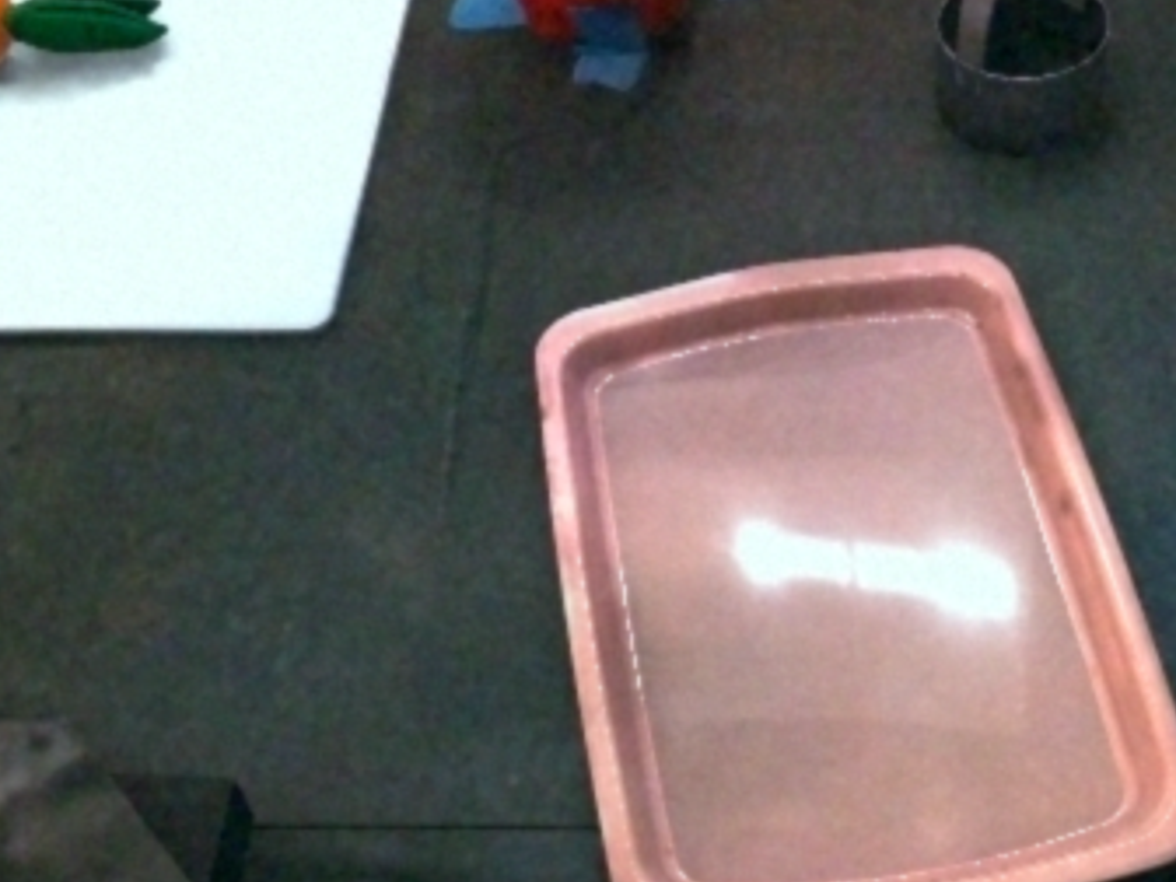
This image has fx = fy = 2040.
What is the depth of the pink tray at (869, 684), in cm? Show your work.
Physical size ≈ 15.3 cm
Opposite edges: (571, 651), (1115, 542)
Size in pixels = √((1115 − 571)² + (651 − 542)²) = 555 px
Depth = focal length × physical size ÷ size in pixels = 2040 × 15.3 ÷ 555 = 56.2 cm
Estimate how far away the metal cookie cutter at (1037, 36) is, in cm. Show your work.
Physical size ≈ 5.6 cm
Opposite edges: (938, 36), (1108, 36)
Size in pixels = 1108 − 938 = 170 px
Depth = focal length × physical size ÷ size in pixels = 2040 × 5.6 ÷ 170 = 67.2 cm
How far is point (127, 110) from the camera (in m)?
0.750
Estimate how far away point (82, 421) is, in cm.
66.1
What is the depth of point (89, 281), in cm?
69.5
